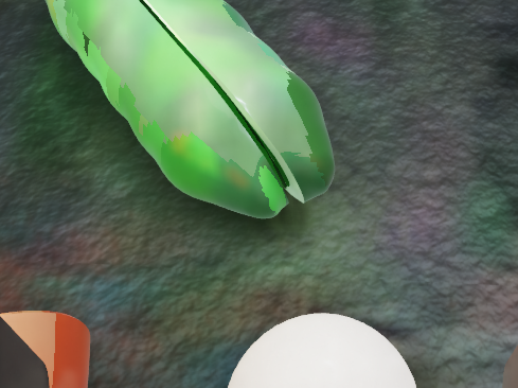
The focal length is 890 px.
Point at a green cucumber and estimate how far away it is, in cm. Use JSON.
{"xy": [251, 111], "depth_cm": 16.6}
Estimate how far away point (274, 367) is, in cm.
14.4
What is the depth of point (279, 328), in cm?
15.3
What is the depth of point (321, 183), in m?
0.17
